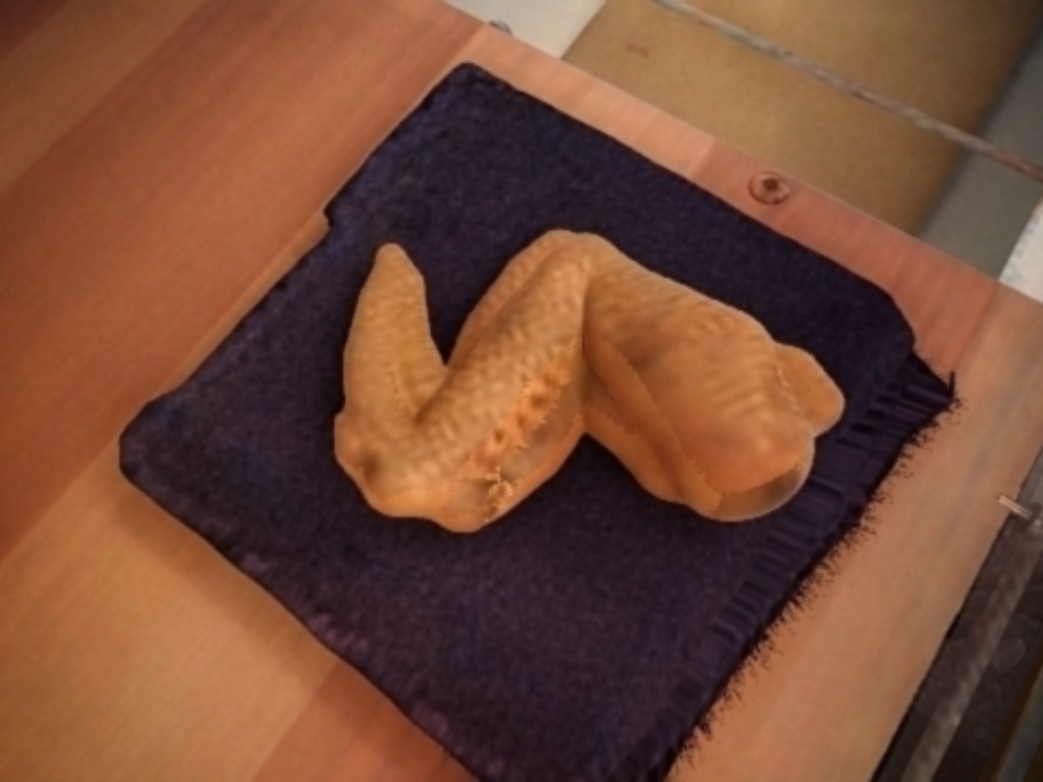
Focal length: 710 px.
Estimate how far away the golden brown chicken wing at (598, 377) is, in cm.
9.8
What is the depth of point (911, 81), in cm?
27.0
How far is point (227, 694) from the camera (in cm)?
11.6
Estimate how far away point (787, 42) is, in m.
0.279
